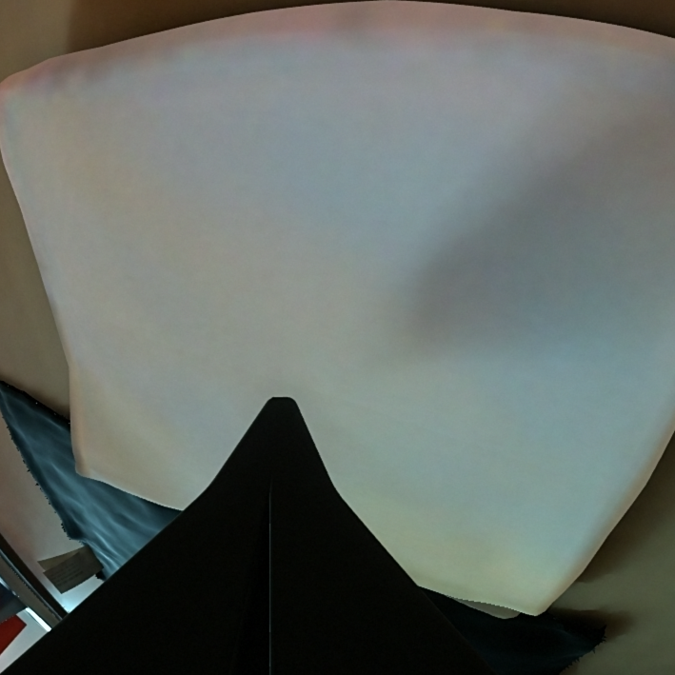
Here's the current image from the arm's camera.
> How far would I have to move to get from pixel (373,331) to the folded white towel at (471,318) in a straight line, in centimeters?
1.8 cm
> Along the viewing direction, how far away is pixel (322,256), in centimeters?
8.3 cm
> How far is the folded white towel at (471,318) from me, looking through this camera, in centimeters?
7.9 cm
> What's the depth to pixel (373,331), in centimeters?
8.8 cm
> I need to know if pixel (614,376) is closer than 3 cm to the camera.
No
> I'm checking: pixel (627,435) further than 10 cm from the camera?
No
